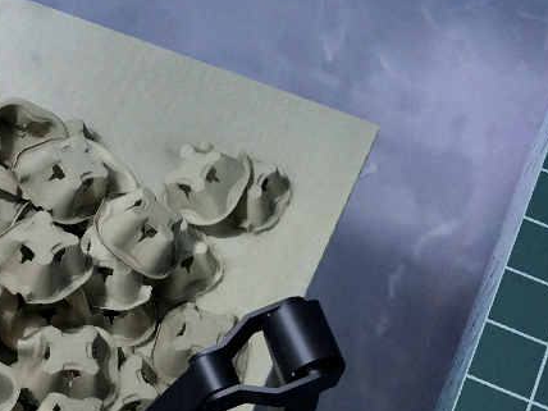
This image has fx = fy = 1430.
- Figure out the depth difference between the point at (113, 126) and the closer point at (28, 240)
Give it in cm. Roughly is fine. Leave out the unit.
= 29
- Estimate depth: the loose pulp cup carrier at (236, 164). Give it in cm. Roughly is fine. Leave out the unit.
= 176
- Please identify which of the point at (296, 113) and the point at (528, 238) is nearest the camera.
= point at (296, 113)
